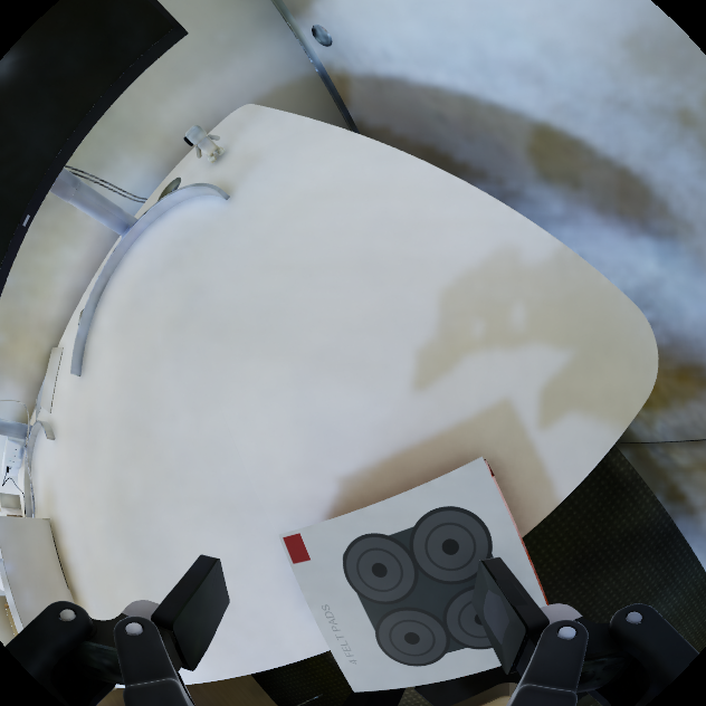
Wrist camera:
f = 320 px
> How far away does the point at x=459, y=356 sit from the point where this was shot?
A: 7 inches
B: 16 inches
A: 7 inches
> How far away does the point at x=528, y=210 sit from the point where this was shot?
A: 55 inches
B: 31 inches
C: 98 inches
D: 18 inches
D: 18 inches
> How far away does the point at x=704, y=374 sit from the point where this was shot?
A: 6 inches
B: 3 inches
C: 2 inches
D: 11 inches
D: 11 inches
> How far away does the point at x=396, y=59 sit from the point where this was shot?
A: 29 inches
B: 9 inches
C: 20 inches
D: 14 inches
D: 14 inches
> How far away does the point at x=617, y=504 sit from the point where this was shot?
A: 17 inches
B: 28 inches
C: 10 inches
D: 47 inches
B: 28 inches
> How far away does the point at x=420, y=114 sit from the point where this was shot?
A: 18 inches
B: 10 inches
A: 18 inches
